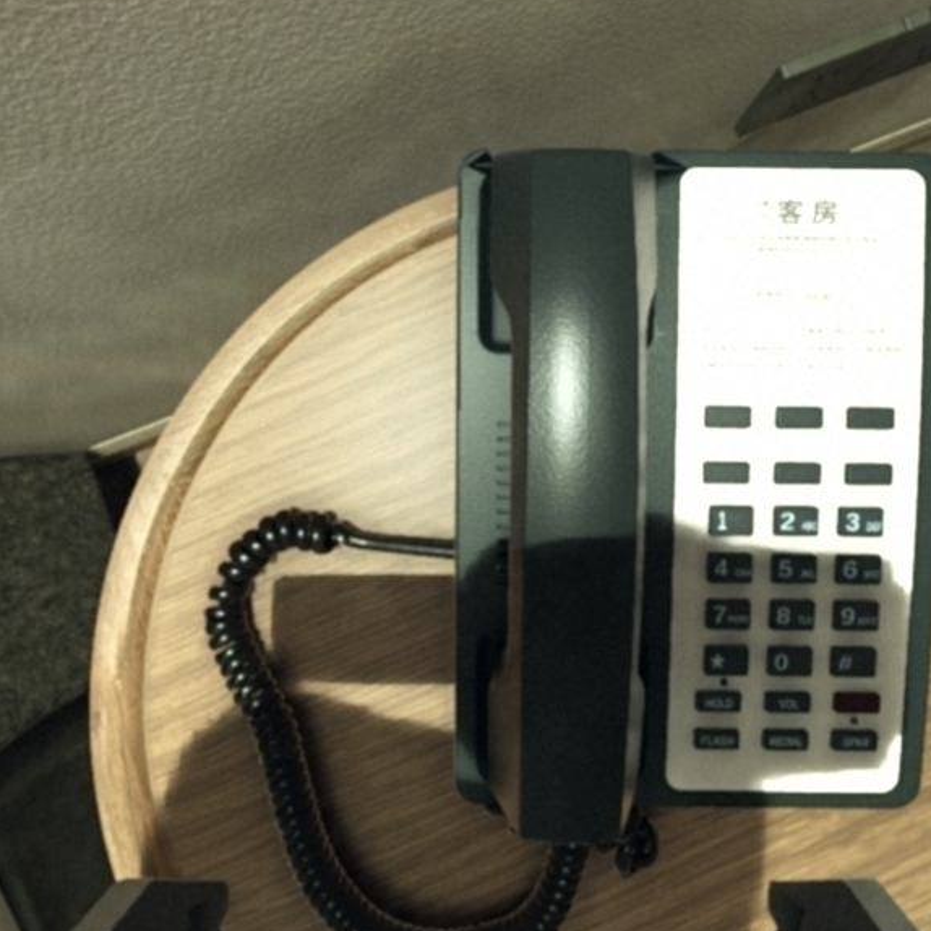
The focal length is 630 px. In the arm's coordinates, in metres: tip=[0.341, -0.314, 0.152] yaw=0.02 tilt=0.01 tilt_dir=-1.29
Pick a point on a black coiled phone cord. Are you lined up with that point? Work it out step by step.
Black coiled phone cord: at (296, 805)
Going straight down, the gripper lands at: (505, 682)
Error right in the image ≈ -0.074 m
Error up in the image ≈ -0.061 m
Image right, in the arm's axes = (cos(yaw), sin(yaw)) = (cos(0.02), sin(0.02)) = (1.000, 0.020)
Image up, in the arm's axes = (-sin(yaw), cos(yaw)) = (-0.020, 1.000)
Move = error right * image right + error up * image up = -0.074 * (1.000, 0.020) + (-0.061) * (-0.020, 1.000) = (-0.073, -0.062) m
Goal = tip + move = (0.341, -0.314) + (-0.073, -0.062) = (0.268, -0.376) m
Distance to move = sqrt((-0.073)^2 + (-0.062)^2) = 0.096 m
Lined up (within 0.02 m)? 0.096 >= 0.02, so no
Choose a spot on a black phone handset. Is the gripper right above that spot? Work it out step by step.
Black phone handset: at (573, 664)
Going straight down, the gripper lands at: (505, 682)
Error right in the image ≈ 0.017 m
Error up in the image ≈ 0.012 m
Image right, in the arm's axes = (cos(yaw), sin(yaw)) = (cos(0.02), sin(0.02)) = (1.000, 0.020)
Image up, in the arm's axes = (-sin(yaw), cos(yaw)) = (-0.020, 1.000)
Move = error right * image right + error up * image up = 0.017 * (1.000, 0.020) + 0.012 * (-0.020, 1.000) = (0.017, 0.012) m
Goal = tip + move = (0.341, -0.314) + (0.017, 0.012) = (0.358, -0.302) m
Distance to move = sqrt(0.017^2 + 0.012^2) = 0.021 m
Lined up (within 0.02 m)? 0.021 >= 0.02, so no
